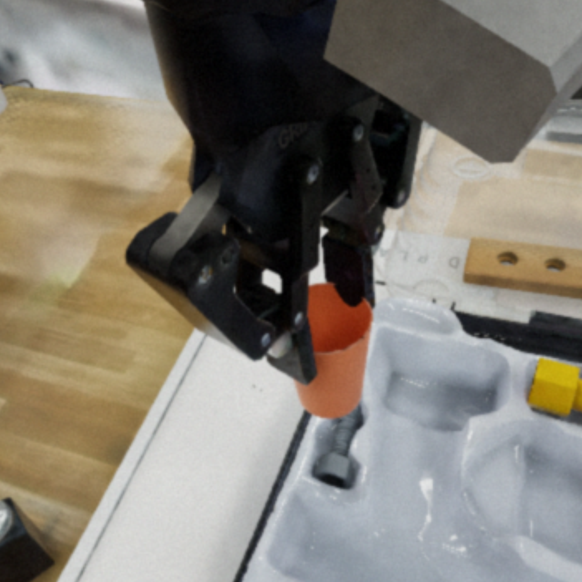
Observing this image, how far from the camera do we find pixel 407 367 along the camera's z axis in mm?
405

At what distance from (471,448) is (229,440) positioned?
147 mm

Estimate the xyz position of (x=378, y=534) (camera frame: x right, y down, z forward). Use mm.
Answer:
(42, 117, 334)

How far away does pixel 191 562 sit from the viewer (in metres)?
0.367

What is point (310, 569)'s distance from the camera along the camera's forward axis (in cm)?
32.8

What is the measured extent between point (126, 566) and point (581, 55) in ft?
1.154

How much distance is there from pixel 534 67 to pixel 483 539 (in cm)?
27.0

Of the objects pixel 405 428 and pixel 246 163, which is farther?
pixel 405 428

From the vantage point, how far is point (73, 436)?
565 millimetres

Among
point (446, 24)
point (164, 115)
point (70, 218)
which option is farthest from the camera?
point (164, 115)

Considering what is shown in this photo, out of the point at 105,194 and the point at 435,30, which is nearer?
the point at 435,30

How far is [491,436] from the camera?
1.140ft

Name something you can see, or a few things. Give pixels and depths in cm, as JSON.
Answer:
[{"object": "black container", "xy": [0, 528], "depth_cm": 44.2}, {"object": "brown wooden block", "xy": [483, 261], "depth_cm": 47.3}, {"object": "grey toy bolt", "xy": [332, 471], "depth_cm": 33.0}]

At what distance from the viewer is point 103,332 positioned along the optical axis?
0.642 m

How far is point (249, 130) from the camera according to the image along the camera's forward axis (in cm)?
18.1

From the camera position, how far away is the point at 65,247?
0.736 metres

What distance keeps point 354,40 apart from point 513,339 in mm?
325

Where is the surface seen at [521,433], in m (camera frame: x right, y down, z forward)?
(0.117, 0.072, 0.353)
